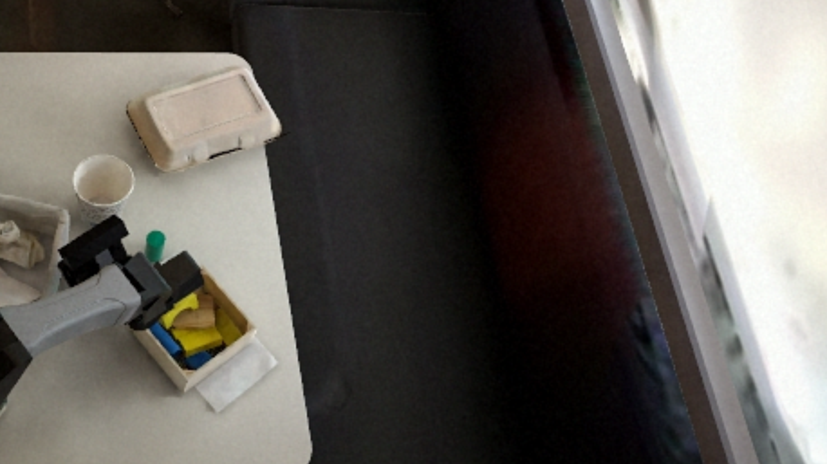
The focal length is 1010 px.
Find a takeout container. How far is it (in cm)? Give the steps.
Location: (176, 129)
Endpoints: (139, 139), (265, 98)
Apparent size = sqrt((265 - 139)^2 + (139 - 98)^2) = 133 px
Real size ≈ 21.9 cm
Depth = focal length * real size / apparent size = 1010 * 21.9 / 133 = 166.3 cm
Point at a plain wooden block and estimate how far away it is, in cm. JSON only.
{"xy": [192, 318], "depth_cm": 153.2}
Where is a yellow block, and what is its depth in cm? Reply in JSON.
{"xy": [197, 340], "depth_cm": 151.6}
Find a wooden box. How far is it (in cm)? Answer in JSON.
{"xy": [228, 304], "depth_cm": 154.3}
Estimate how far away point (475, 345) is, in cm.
197.0
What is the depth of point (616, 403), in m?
1.664
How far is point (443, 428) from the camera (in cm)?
186.6
